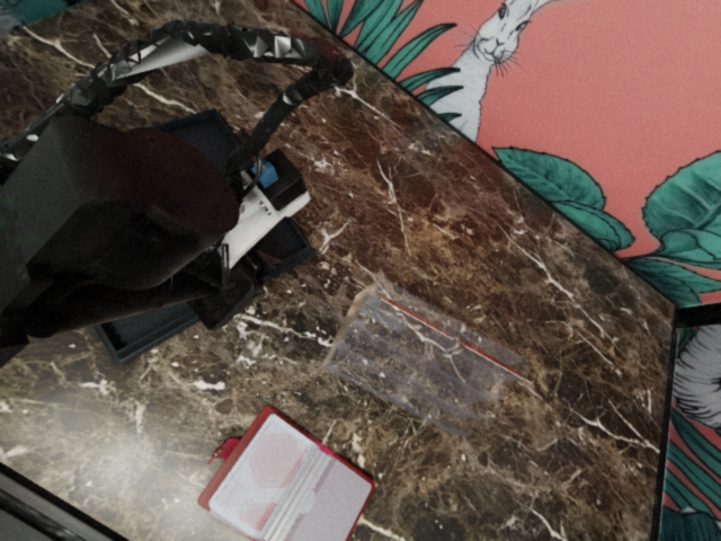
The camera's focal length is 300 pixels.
Give the depth of the red card holder at (265,462) relative to the camera. [cm] 30.9 cm
What is the Euclidean distance between the red card holder at (265,462) and the spot at (432,424) (cm)? 20.6 cm
Of the two, the spot at (596,362) and the spot at (608,507), which one is farther back? The spot at (596,362)
What depth does the camera see the spot at (177,85) at (cm)? 42.3 cm
How far apart are the spot at (149,426) and the spot at (608,507) in real space, point to point (cm)? 60.7 cm
